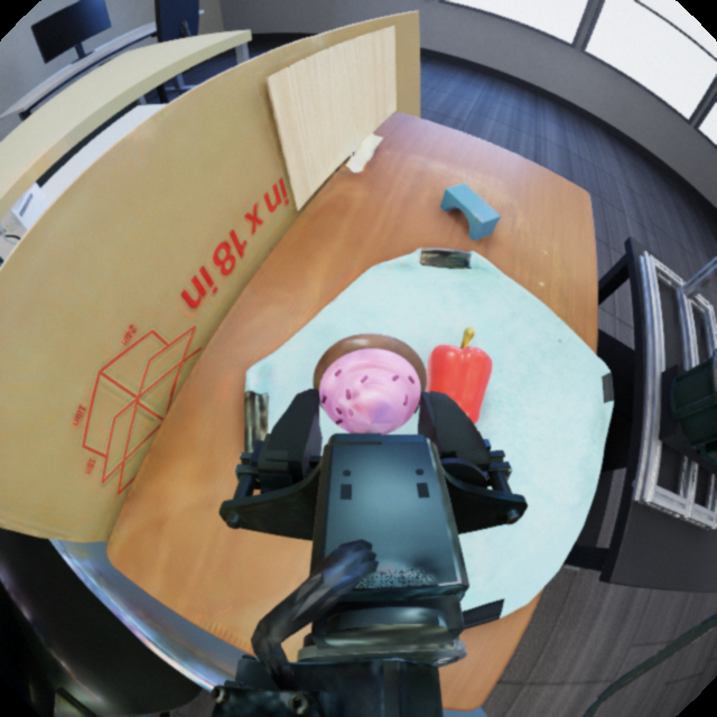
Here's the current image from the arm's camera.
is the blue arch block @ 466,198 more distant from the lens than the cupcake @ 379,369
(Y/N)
Y.

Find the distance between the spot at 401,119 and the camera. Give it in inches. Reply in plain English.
The range from the camera to the spot at 401,119 is 16.8 inches.

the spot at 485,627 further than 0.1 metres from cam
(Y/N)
Y.

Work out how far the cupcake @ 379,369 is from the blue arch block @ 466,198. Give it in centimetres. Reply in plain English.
The cupcake @ 379,369 and the blue arch block @ 466,198 are 26.8 centimetres apart.

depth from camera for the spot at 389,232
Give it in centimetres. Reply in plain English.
In camera coordinates, the spot at 389,232 has a depth of 31.9 centimetres.

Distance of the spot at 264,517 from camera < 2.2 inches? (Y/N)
N.

